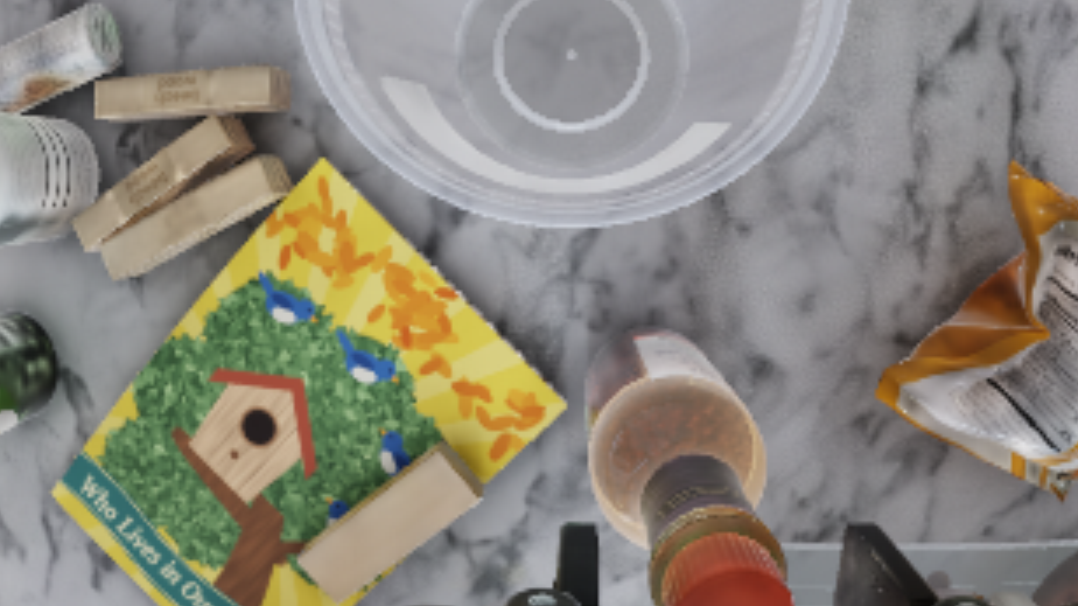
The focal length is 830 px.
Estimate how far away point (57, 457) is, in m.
0.312
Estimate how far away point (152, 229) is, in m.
0.270
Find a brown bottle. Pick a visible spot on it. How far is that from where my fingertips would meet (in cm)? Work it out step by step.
Where the fingertips would meet: at (715, 559), depth ~ 16.7 cm
Brown bottle: at (642, 457), depth ~ 20.3 cm
Ahead = object depth - fingertip depth = 20.3 - 16.7 = 3.6 cm
Right of the fingertips ~ -1.3 cm
Down from the fingertips ~ -1.8 cm
Straight-line distance = sqrt(ahead**2 + right**2 + down**2) = sqrt(3.6**2 + (-1.3)**2 + (-1.8)**2) = 4.2 cm
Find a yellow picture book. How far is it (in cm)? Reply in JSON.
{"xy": [288, 404], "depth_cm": 30.2}
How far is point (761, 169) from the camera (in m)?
0.298
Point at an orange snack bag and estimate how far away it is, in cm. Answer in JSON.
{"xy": [1030, 355], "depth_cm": 27.1}
